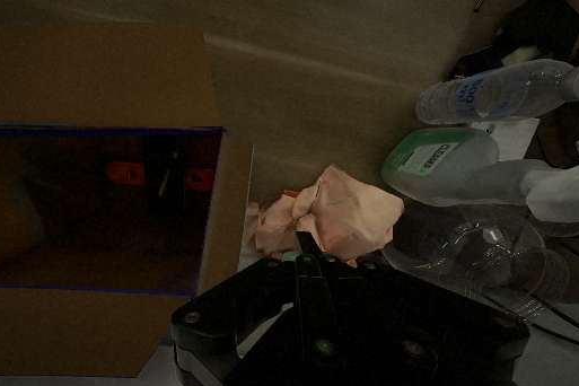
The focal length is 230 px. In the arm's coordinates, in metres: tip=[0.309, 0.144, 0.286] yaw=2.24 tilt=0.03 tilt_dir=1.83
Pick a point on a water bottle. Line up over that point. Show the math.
Water bottle: at (540, 87)
Where the gripper would land: (270, 175)
Gap right in the image ≈ 0.252 m
Gap up in the image ≈ 0.126 m
Image right, in the arm's axes = (cos(yaw), sin(yaw)) = (cos(2.24), sin(2.24)) = (-0.620, 0.784)
Image up, in the arm's axes = (-sin(yaw), cos(yaw)) = (-0.784, -0.620)
Move = gap right * image right + gap up * image up = 0.252 * (-0.620, 0.784) + 0.126 * (-0.784, -0.620) = (-0.255, 0.119) m
Target = tip + move = (0.309, 0.144) + (-0.255, 0.119) = (0.054, 0.263) m
Length of the move = sqrt((-0.255)^2 + 0.119^2) = 0.281 m
Lined up to begin with (within 0.02 m)? 0.281 >= 0.02, so no
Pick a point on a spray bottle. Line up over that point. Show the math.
Spray bottle: at (421, 154)
Where the gripper would land: (270, 175)
Gap right in the image ≈ 0.216 m
Gap up in the image ≈ 0.051 m
Image right, in the arm's axes = (cos(yaw), sin(yaw)) = (cos(2.24), sin(2.24)) = (-0.620, 0.784)
Image up, in the arm's axes = (-sin(yaw), cos(yaw)) = (-0.784, -0.620)
Move = gap right * image right + gap up * image up = 0.216 * (-0.620, 0.784) + 0.051 * (-0.784, -0.620) = (-0.174, 0.138) m
Target = tip + move = (0.309, 0.144) + (-0.174, 0.138) = (0.135, 0.282) m
Length of the move = sqrt((-0.174)^2 + 0.138^2) = 0.222 m
Lined up to begin with (within 0.02 m)? 0.222 >= 0.02, so no
